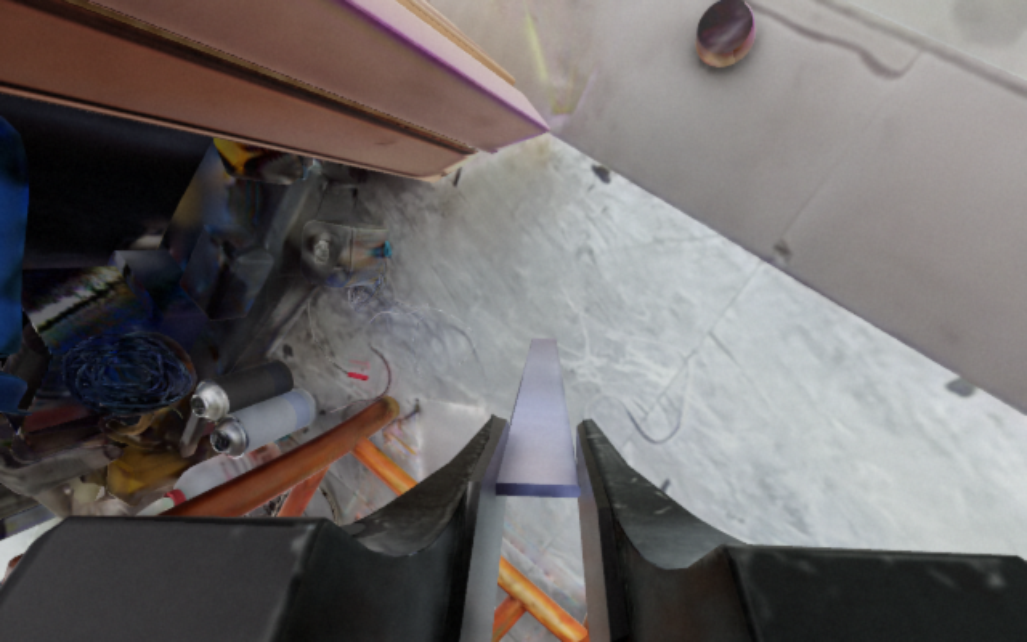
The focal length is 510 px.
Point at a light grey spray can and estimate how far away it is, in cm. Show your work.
Position in the image: (297, 403)
Edges: (255, 404), (269, 442)
Size in pixels = √((269 - 255)² + (442 - 404)²) = 40 px
Actual size ≈ 5.8 cm
Depth = focal length × actual size / size in pixels = 510 × 5.8 / 40 = 74.0 cm
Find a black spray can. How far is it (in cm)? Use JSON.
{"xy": [252, 390], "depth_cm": 73.3}
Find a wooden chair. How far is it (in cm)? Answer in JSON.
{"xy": [241, 490], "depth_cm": 48.9}
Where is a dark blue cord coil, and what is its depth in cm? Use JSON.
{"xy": [101, 352], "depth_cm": 61.9}
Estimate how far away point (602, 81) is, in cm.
55.8
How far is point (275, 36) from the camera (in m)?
0.27
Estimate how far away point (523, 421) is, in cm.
16.6
